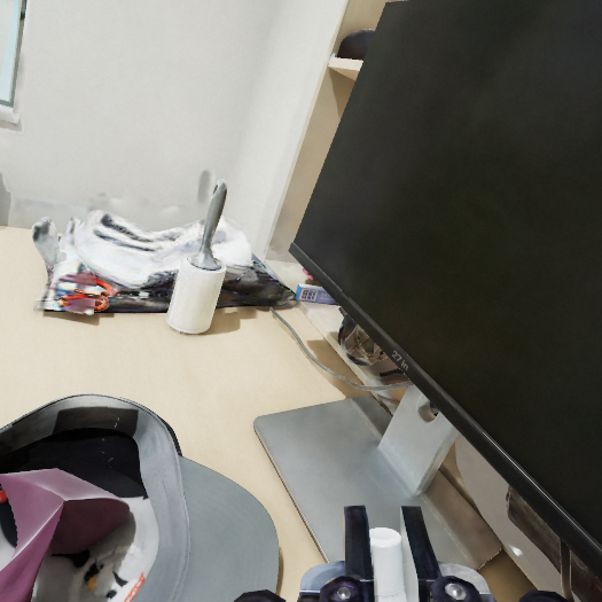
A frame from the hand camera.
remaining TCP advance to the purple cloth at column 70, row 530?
about 13.2 centimetres

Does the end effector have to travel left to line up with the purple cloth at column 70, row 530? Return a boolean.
true

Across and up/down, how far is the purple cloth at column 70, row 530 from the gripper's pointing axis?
left: 19.7 centimetres / down: 7.4 centimetres

